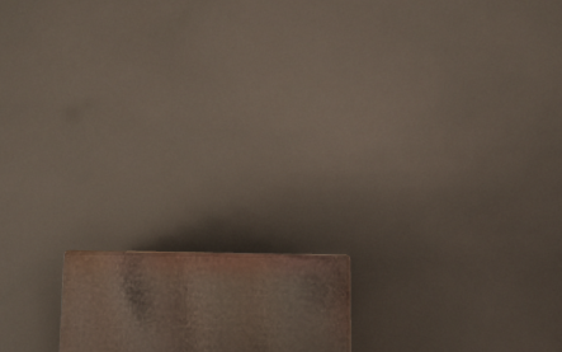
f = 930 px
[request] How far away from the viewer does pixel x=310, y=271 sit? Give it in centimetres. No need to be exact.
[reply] 15 cm
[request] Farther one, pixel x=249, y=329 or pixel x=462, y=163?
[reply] pixel x=462, y=163
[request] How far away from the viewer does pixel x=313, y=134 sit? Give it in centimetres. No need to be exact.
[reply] 21 cm
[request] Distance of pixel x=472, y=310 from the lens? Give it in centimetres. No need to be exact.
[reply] 21 cm
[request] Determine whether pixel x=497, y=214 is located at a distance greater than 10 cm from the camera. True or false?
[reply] true
